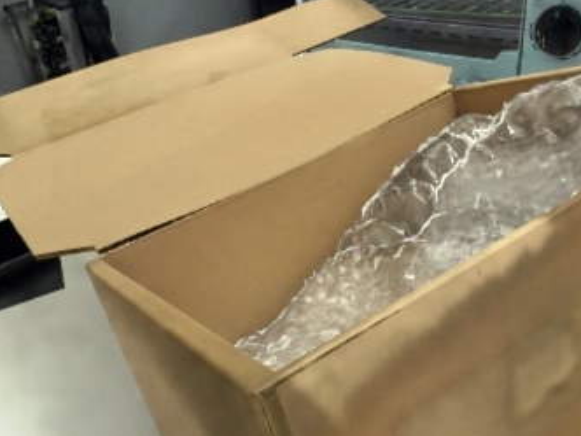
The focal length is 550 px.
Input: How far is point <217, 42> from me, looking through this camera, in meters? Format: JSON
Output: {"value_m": 0.455}
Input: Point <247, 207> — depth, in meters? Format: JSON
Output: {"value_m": 0.266}
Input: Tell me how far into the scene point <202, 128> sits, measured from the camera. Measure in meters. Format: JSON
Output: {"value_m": 0.341}
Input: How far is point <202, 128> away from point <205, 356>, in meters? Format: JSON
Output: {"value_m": 0.247}
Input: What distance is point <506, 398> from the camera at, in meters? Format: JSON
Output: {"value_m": 0.127}
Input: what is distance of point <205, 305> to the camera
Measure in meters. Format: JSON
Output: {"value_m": 0.258}
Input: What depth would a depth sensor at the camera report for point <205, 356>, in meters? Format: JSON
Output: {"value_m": 0.112}
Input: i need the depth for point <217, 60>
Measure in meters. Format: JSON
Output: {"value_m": 0.438}
